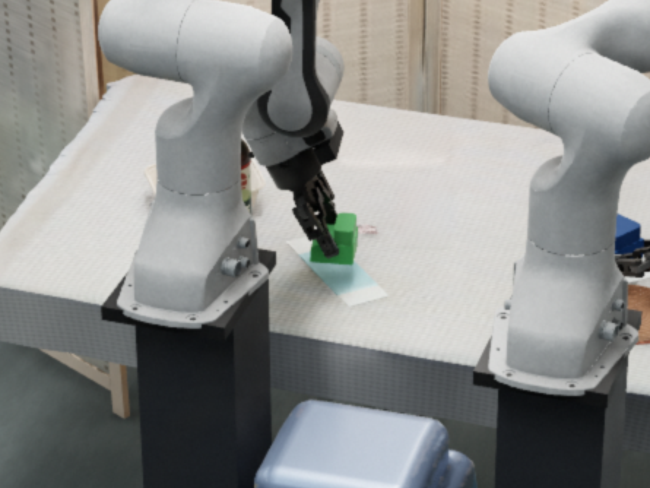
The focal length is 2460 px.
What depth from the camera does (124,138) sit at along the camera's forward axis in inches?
159.80

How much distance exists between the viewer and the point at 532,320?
303.2cm

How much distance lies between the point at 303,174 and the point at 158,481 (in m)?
0.501

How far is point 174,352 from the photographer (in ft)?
10.771

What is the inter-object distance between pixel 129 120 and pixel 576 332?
1304 millimetres

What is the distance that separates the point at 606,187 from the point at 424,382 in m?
0.623

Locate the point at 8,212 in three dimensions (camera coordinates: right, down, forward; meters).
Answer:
(-0.598, -0.059, 4.641)

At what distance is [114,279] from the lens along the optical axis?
366.8 cm

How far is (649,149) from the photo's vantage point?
9.537 ft

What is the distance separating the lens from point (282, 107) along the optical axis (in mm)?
3406

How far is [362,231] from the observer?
12.410 feet

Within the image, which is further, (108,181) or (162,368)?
(108,181)

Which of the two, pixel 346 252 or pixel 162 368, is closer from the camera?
pixel 162 368

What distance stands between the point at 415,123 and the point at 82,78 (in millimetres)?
612

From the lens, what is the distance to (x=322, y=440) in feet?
10.671

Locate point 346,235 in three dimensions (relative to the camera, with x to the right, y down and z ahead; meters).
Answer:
(0.032, -0.012, 3.610)

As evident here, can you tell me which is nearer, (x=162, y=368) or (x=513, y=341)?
(x=513, y=341)
